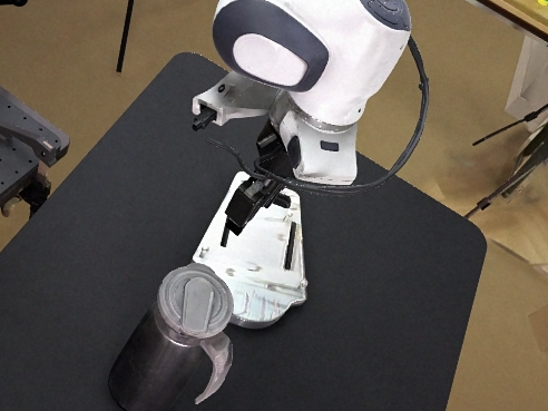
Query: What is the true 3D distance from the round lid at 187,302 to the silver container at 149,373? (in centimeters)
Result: About 12.6 cm apart.
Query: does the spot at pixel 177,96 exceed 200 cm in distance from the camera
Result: no
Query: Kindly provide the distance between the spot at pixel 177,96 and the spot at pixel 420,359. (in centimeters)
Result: About 61.5 cm apart.
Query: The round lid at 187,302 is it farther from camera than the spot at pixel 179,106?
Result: no
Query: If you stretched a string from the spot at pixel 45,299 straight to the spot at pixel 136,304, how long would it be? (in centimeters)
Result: Roughly 12.5 cm in a straight line.
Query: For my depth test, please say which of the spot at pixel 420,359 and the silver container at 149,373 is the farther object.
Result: It would be the spot at pixel 420,359.
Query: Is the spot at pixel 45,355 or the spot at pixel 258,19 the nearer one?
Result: the spot at pixel 258,19
